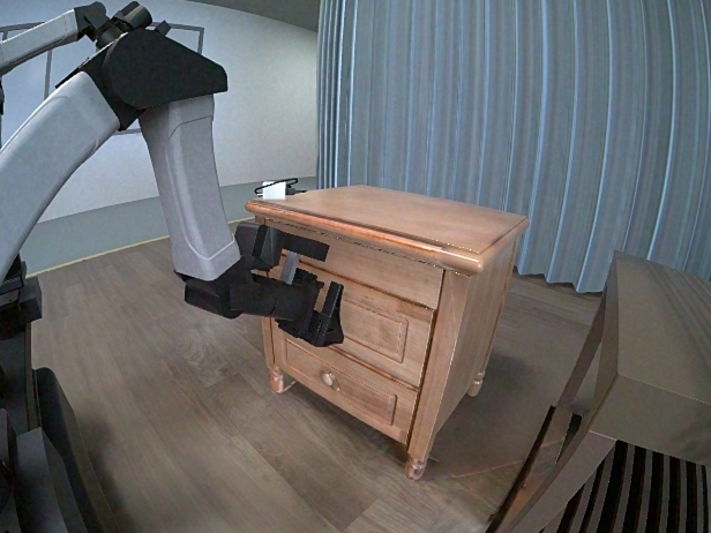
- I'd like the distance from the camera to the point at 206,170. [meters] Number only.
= 0.287
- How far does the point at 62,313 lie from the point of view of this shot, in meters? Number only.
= 1.068
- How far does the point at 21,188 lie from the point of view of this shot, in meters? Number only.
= 0.125
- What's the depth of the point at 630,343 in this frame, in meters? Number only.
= 0.251
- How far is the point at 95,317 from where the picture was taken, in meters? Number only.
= 1.082
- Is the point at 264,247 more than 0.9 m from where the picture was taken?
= no
